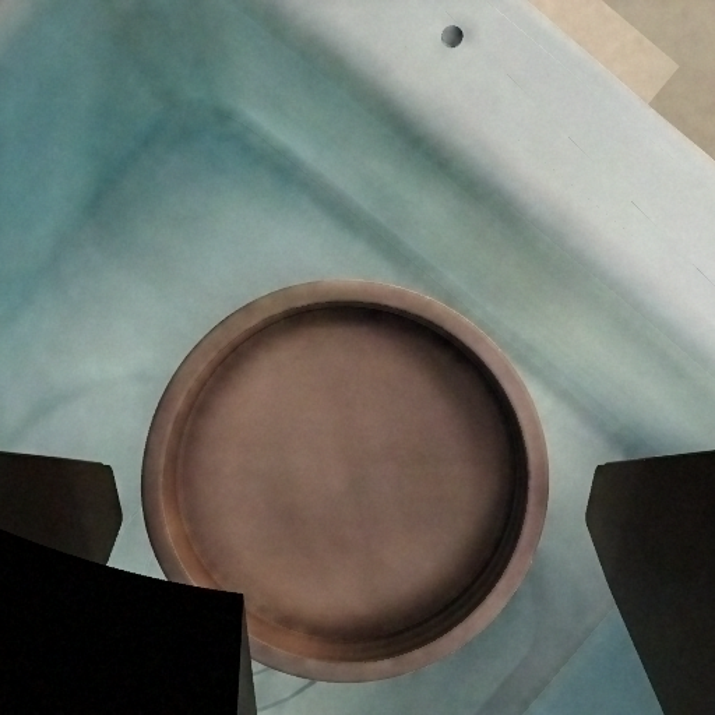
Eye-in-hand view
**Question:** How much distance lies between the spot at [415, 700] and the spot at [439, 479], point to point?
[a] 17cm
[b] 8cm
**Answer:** b

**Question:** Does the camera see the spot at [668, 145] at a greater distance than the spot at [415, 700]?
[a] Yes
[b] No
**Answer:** b

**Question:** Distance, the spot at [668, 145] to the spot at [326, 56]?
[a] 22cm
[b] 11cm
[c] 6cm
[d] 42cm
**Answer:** c

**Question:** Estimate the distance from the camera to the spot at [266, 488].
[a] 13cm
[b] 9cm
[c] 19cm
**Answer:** a

